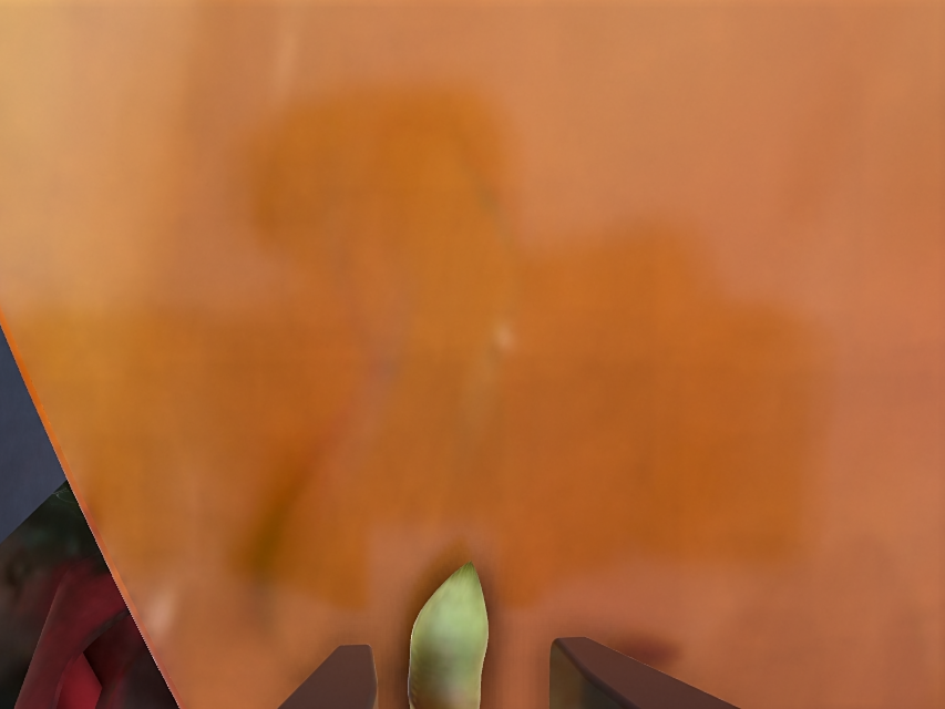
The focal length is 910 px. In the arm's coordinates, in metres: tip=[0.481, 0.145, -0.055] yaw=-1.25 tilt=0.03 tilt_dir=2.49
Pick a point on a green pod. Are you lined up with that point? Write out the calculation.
Green pod: at (438, 633)
Spot straight below the gripper: (455, 662)
Gap right in the image ~ -0.003 m
Gap up in the image ~ 0.003 m
Image right, in the arm's axes = (cos(yaw), sin(yaw)) = (cos(-1.25), sin(-1.25)) = (0.315, -0.949)
Image up, in the arm's axes = (-sin(yaw), cos(yaw)) = (0.949, 0.315)
Move = gap right * image right + gap up * image up = -0.003 * (0.315, -0.949) + 0.003 * (0.949, 0.315) = (0.002, 0.004) m
Target = tip + move = (0.481, 0.145) + (0.002, 0.004) = (0.483, 0.149) m
Length of the move = sqrt(0.002**2 + 0.004**2) = 0.004 m
Lined up (within 0.02 m)? 0.004 < 0.02, so yes
